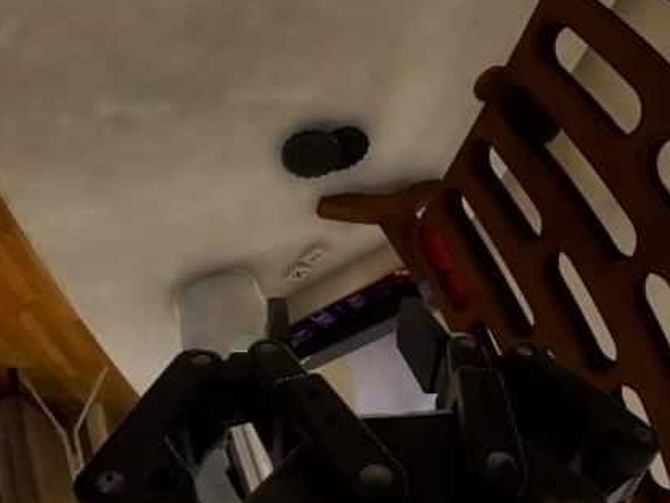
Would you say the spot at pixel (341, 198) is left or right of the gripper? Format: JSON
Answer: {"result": "right"}
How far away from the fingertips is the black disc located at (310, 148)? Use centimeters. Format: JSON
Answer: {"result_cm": 10.2}
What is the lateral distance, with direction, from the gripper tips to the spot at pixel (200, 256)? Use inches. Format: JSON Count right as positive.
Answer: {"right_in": -2.9}
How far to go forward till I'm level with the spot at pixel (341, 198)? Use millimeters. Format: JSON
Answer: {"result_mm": 126}
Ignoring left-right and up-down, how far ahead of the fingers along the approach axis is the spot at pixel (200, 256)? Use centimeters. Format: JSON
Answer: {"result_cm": 12.9}
